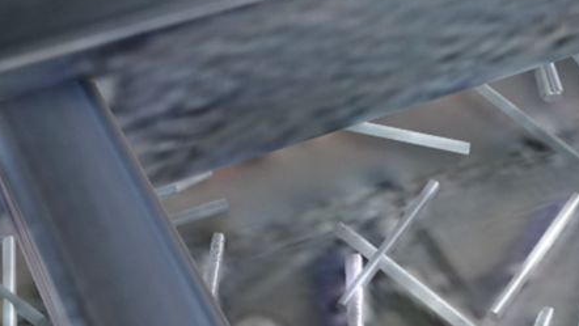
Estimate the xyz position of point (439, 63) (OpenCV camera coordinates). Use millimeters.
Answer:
(29, -19, 238)

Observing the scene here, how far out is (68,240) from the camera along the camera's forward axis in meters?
0.176

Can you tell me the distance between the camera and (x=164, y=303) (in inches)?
6.59

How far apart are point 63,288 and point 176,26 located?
54 mm

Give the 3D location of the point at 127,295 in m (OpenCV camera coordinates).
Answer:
(-0.022, 0.018, 0.169)

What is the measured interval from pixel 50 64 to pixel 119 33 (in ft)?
0.040

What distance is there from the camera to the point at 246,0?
0.208 meters

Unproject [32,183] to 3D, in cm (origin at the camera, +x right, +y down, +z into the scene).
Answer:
(-3.8, 0.3, 18.5)

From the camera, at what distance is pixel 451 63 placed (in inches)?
9.41

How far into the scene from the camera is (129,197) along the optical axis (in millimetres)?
183

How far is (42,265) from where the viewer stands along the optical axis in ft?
0.581

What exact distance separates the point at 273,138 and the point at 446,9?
0.040 metres

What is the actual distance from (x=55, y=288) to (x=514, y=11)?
4.32 inches

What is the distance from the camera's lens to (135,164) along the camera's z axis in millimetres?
189

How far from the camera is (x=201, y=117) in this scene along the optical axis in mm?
220

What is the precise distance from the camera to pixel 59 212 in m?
0.180
